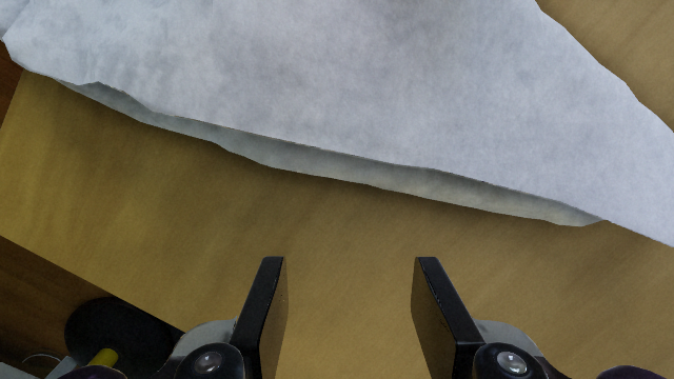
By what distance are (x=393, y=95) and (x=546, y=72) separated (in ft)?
0.210

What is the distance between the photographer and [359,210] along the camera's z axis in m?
0.171

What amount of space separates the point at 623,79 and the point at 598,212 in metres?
0.063

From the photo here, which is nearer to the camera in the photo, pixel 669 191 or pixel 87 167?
pixel 669 191

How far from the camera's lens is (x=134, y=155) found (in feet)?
0.530

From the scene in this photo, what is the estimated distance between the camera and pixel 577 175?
0.142 m

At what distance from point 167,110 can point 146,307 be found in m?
0.136

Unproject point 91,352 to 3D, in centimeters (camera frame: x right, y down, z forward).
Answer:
(-79.3, 52.5, 105.7)

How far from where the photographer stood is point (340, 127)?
121 millimetres

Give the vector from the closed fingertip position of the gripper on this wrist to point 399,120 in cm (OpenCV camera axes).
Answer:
(2.0, -5.6, 1.9)

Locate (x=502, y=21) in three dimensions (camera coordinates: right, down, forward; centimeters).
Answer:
(5.9, -6.0, 11.7)

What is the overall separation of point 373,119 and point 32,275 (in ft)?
4.541

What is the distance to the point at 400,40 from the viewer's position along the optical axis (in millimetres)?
113

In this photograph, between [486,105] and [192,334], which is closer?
[192,334]

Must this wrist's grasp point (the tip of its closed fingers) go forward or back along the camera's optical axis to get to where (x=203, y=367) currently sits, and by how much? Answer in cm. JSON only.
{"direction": "back", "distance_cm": 4.9}

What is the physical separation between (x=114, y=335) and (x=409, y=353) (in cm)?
119.1

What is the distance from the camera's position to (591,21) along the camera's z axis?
142mm

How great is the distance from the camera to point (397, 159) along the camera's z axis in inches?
5.15

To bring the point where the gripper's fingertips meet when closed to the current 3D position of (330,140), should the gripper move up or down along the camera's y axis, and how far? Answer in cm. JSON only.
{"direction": "up", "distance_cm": 4.8}

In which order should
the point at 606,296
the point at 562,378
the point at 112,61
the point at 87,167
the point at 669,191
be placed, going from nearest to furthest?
the point at 562,378 → the point at 112,61 → the point at 669,191 → the point at 87,167 → the point at 606,296

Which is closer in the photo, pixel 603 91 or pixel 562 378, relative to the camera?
pixel 562 378

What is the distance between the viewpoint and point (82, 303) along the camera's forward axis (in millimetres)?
1081

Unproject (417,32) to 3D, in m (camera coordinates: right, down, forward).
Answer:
(0.028, -0.054, 0.112)

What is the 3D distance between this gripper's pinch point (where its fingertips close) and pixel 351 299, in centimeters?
8.9

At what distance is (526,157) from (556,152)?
14 mm

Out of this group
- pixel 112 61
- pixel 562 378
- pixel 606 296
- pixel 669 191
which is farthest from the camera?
pixel 606 296

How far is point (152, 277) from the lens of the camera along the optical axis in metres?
0.184
